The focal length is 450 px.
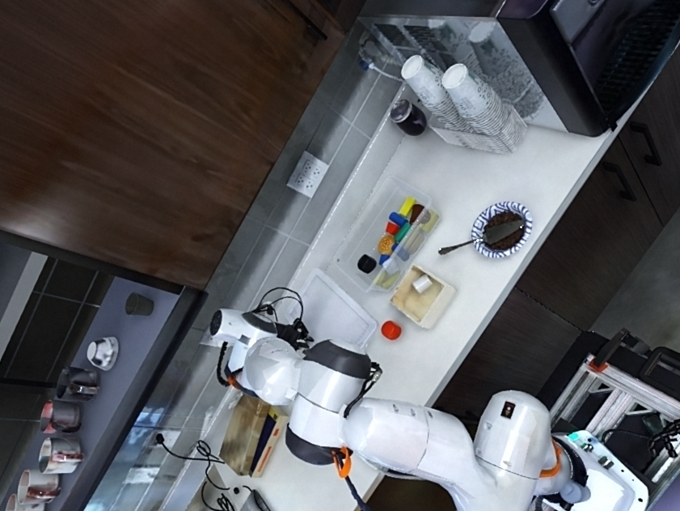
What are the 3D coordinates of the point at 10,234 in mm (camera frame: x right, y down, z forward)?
(-567, -35, 729)

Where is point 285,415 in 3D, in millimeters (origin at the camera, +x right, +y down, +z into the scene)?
(-194, 559, 1525)

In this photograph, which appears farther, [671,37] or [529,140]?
[529,140]

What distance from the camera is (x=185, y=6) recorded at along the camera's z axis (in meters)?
0.747

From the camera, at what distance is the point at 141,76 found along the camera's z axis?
29.41 inches

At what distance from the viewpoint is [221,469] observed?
65.67 inches

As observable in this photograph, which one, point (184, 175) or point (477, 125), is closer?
point (184, 175)

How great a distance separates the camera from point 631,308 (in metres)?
1.776

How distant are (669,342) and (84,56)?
191.5 centimetres

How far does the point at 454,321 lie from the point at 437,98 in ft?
1.909

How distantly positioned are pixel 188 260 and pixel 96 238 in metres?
0.189

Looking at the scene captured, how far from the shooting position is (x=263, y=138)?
3.034ft

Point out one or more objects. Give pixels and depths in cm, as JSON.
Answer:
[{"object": "blue patterned paper bowl", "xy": [522, 236], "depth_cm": 119.4}, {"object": "box", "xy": [279, 417], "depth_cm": 149.5}, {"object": "mug", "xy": [61, 419], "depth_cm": 103.4}]

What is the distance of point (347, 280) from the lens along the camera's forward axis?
1.555 meters

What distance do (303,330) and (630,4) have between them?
109.3cm

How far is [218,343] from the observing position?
147.8 centimetres

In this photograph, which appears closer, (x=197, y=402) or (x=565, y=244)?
(x=565, y=244)

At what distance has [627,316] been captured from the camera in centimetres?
177.3
